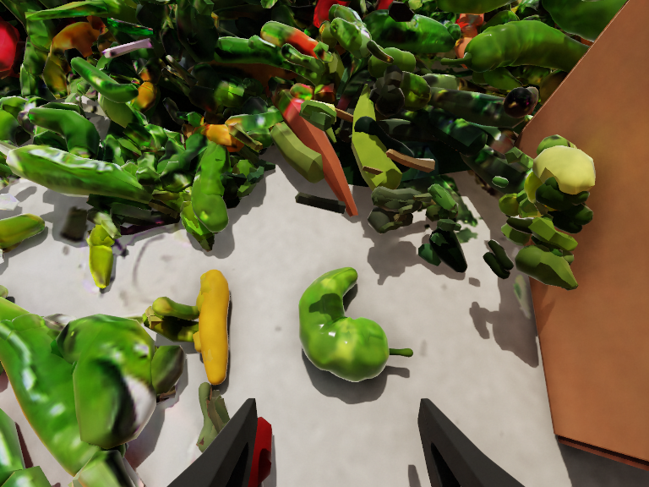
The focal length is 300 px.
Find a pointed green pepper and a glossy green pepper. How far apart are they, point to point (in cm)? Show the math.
Pointed green pepper: at (523, 45), depth ≈ 20.8 cm
Glossy green pepper: at (366, 355), depth ≈ 14.6 cm
Gap across the image ≈ 22.7 cm
Depth gap = 20.8 - 14.6 = 6.2 cm
Straight-line distance = √(gap across the image² + depth gap²) = √(22.7² + 6.2²) = 23.5 cm
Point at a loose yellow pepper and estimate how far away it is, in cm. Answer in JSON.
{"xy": [212, 298], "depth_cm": 17.5}
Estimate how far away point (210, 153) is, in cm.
20.6
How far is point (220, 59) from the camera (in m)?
0.218
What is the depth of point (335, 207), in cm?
12.9
